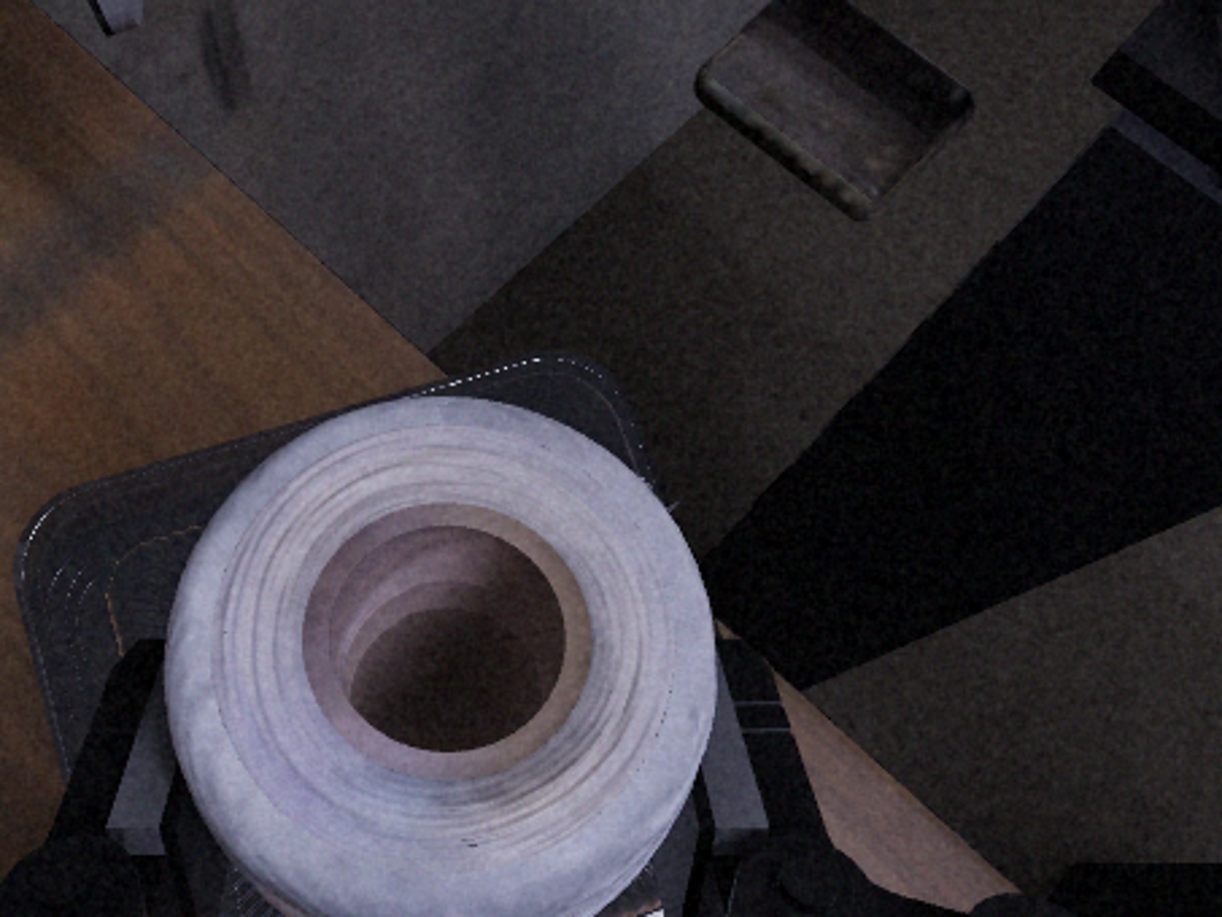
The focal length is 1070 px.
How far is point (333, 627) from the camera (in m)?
0.092
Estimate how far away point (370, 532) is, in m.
0.093
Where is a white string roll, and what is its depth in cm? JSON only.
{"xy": [368, 602], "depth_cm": 10.2}
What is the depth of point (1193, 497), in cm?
45.4
